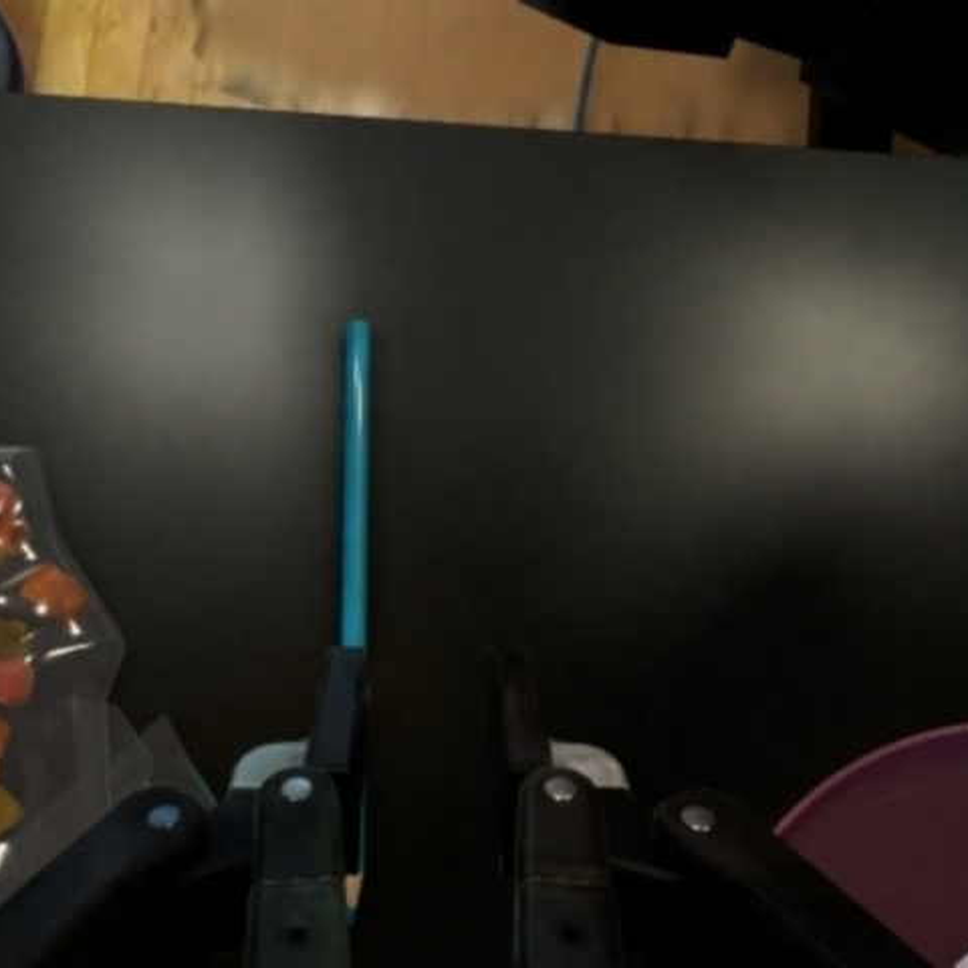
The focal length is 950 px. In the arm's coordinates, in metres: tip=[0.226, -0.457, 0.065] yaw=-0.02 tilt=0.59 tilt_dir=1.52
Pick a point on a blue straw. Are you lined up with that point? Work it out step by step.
Blue straw: pixel (351, 549)
Going straight down, the gripper lands at: (414, 690)
Error right in the picture ~ -0.018 m
Error up in the picture ~ 0.041 m
Picture right, in the arm's axes = (cos(yaw), sin(yaw)) = (cos(-0.02), sin(-0.02)) = (1.000, -0.020)
Picture up, in the arm's axes = (-sin(yaw), cos(yaw)) = (0.020, 1.000)
Move = error right * picture right + error up * picture up = -0.018 * (1.000, -0.020) + 0.041 * (0.020, 1.000) = (-0.017, 0.041) m
Target = tip + move = (0.226, -0.457) + (-0.017, 0.041) = (0.209, -0.416) m
Length of the move = sqrt((-0.017)**2 + 0.041**2) = 0.044 m
Lined up (within 0.02 m)? 0.044 >= 0.02, so no
